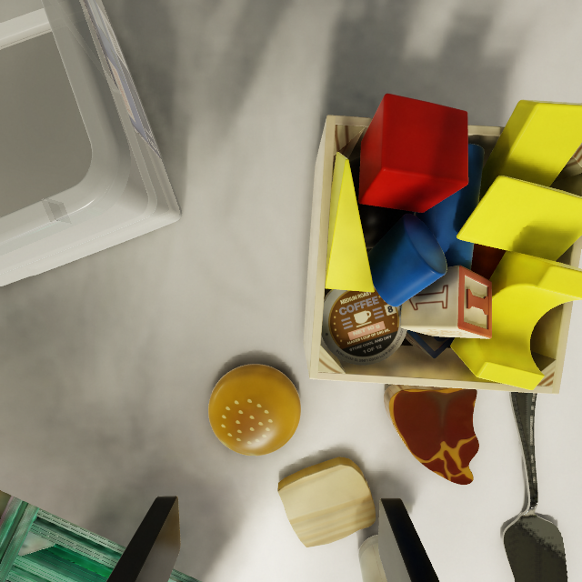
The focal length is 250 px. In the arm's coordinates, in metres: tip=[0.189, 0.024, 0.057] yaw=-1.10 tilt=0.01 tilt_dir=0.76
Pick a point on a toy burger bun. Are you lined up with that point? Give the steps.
Toy burger bun: pixel (263, 414)
Where the gripper would land: (285, 387)
Error right in the image ≈ -0.016 m
Error up in the image ≈ -0.016 m
Image right, in the arm's axes = (cos(yaw), sin(yaw)) = (cos(-1.10), sin(-1.10)) = (0.454, -0.891)
Image up, in the arm's axes = (-sin(yaw), cos(yaw)) = (0.891, 0.454)
Move = error right · image right + error up · image up = -0.016 · (0.454, -0.891) + (-0.016) · (0.891, 0.454) = (-0.022, 0.007) m
Goal = tip + move = (0.189, 0.024) + (-0.022, 0.007) = (0.167, 0.031) m
Length of the move = √((-0.022)² + 0.007²) = 0.023 m
Lined up (within 0.02 m)? 0.023 ≥ 0.02, so no
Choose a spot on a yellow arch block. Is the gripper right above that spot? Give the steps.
Yellow arch block: pixel (519, 296)
Where the gripper would land: (285, 387)
Error right in the image ≈ 0.115 m
Error up in the image ≈ 0.075 m
Image right, in the arm's axes = (cos(yaw), sin(yaw)) = (cos(-1.10), sin(-1.10)) = (0.454, -0.891)
Image up, in the arm's axes = (-sin(yaw), cos(yaw)) = (0.891, 0.454)
Move = error right · image right + error up · image up = 0.115 · (0.454, -0.891) + 0.075 · (0.891, 0.454) = (0.119, -0.068) m
Goal = tip + move = (0.189, 0.024) + (0.119, -0.068) = (0.308, -0.044) m
Length of the move = √(0.119² + (-0.068)²) = 0.137 m
Lined up (within 0.02 m)? 0.137 ≥ 0.02, so no
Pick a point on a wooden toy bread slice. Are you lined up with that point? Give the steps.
Wooden toy bread slice: pixel (329, 499)
Where the gripper would land: (285, 387)
Error right in the image ≈ 0.034 m
Error up in the image ≈ -0.092 m
Image right, in the arm's axes = (cos(yaw), sin(yaw)) = (cos(-1.10), sin(-1.10)) = (0.454, -0.891)
Image up, in the arm's axes = (-sin(yaw), cos(yaw)) = (0.891, 0.454)
Move = error right · image right + error up · image up = 0.034 · (0.454, -0.891) + (-0.092) · (0.891, 0.454) = (-0.067, -0.072) m
Goal = tip + move = (0.189, 0.024) + (-0.067, -0.072) = (0.122, -0.048) m
Length of the move = √((-0.067)² + (-0.072)²) = 0.098 m
Lined up (within 0.02 m)? 0.098 ≥ 0.02, so no
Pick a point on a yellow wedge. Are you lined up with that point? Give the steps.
Yellow wedge: pixel (342, 258)
Where the gripper would land: (285, 387)
Error right in the image ≈ 0.028 m
Error up in the image ≈ 0.093 m
Image right, in the arm's axes = (cos(yaw), sin(yaw)) = (cos(-1.10), sin(-1.10)) = (0.454, -0.891)
Image up, in the arm's axes = (-sin(yaw), cos(yaw)) = (0.891, 0.454)
Move = error right · image right + error up · image up = 0.028 · (0.454, -0.891) + 0.093 · (0.891, 0.454) = (0.096, 0.017) m
Goal = tip + move = (0.189, 0.024) + (0.096, 0.017) = (0.285, 0.041) m
Length of the move = √(0.096² + 0.017²) = 0.097 m
Lined up (within 0.02 m)? 0.097 ≥ 0.02, so no
